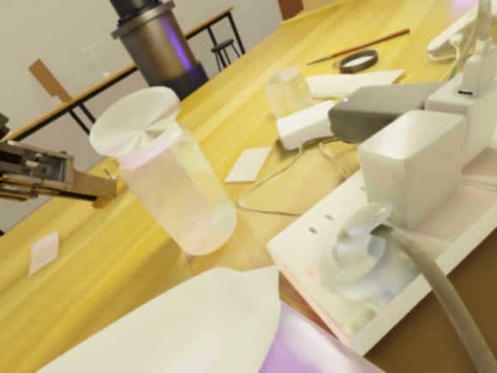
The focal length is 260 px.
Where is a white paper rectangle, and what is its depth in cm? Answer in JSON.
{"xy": [41, 249], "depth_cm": 33.5}
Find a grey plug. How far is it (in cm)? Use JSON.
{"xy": [362, 248], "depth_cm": 11.4}
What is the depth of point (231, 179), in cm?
27.8
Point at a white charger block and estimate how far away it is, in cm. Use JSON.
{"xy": [416, 181], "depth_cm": 11.0}
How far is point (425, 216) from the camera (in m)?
0.126
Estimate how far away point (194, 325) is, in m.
0.074
